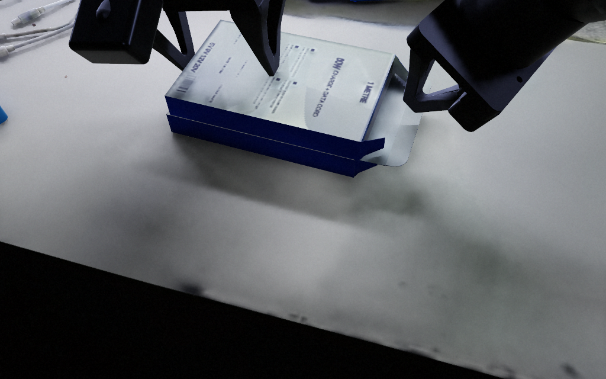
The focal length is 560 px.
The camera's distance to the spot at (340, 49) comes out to 17.6 in.
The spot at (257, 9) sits 13.7 in from the camera.
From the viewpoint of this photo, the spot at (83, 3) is 12.4 in away.
